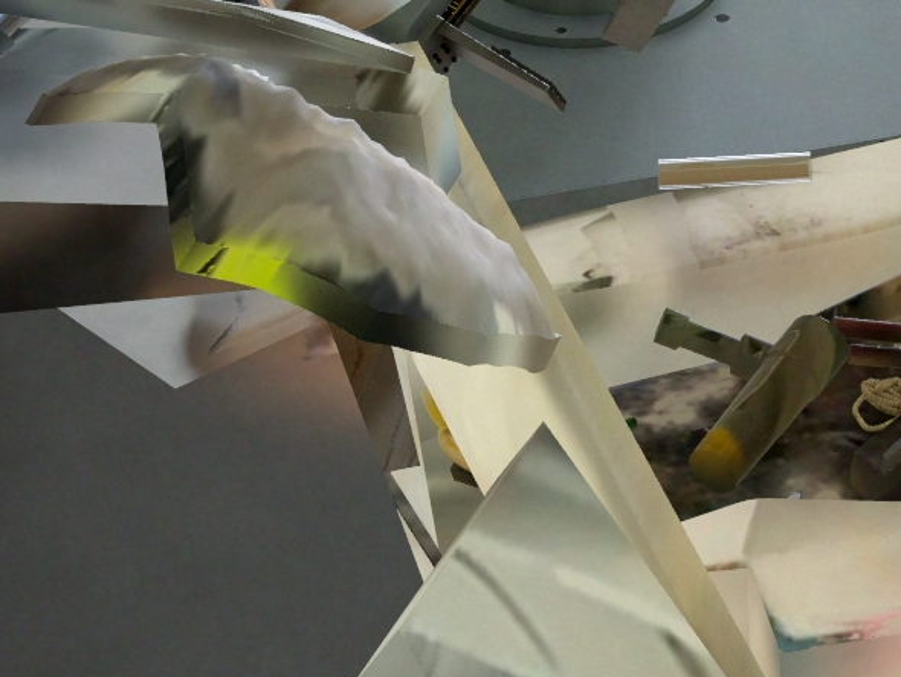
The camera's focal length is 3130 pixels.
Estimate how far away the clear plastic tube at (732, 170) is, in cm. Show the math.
Physical span ≈ 10.1 cm
Edges: (658, 174), (812, 166)
Span in the image = √((812 - 658)² + (174 - 166)²) = 154 px
Distance = focal length · physical span / span in the image = 3130 · 10.1 / 154 = 205.3 cm
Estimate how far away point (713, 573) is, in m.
1.770
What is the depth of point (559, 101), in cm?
191.2
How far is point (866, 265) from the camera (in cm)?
202.8
